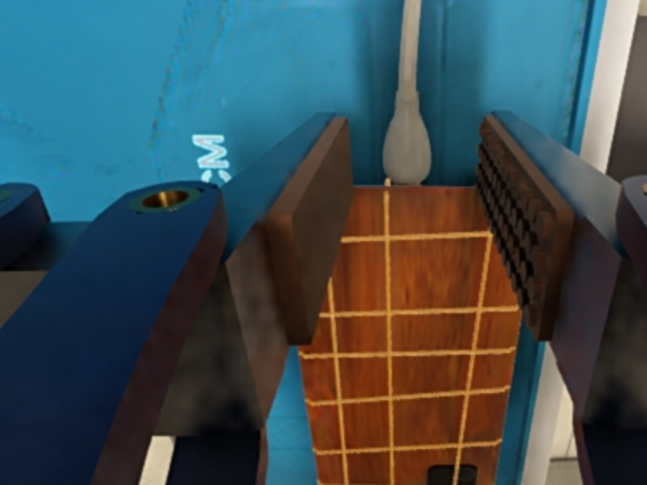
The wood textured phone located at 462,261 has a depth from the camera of 12 centimetres.
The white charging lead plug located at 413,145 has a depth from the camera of 11 centimetres.
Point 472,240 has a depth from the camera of 12 centimetres.
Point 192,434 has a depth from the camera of 5 centimetres.
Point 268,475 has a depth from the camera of 21 centimetres.
